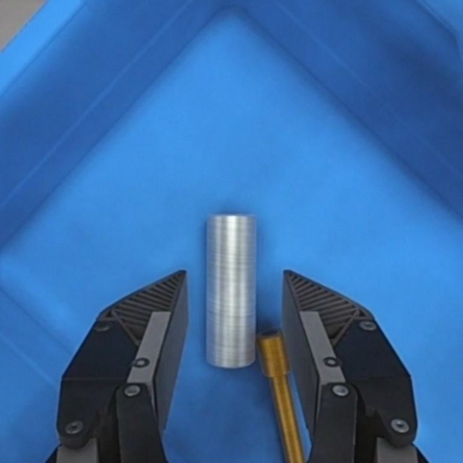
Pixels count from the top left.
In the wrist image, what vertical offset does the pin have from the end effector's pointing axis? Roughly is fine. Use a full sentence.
Viewed through the wrist-mounted camera, the pin is displaced vertically from the gripper's boresight by 4 centimetres down.
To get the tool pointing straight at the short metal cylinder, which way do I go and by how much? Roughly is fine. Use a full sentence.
To aim the arm at the short metal cylinder, jog it 0 centimetres right and 1 centimetre up.
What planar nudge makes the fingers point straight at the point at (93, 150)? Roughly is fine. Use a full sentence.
Lining the jaws up with the point at (93, 150) requires a translation of 7 centimetres left and 6 centimetres up.
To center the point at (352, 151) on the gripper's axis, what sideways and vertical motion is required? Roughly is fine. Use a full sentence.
To point right at the point at (352, 151), I need to shift 6 centimetres right and 6 centimetres up.
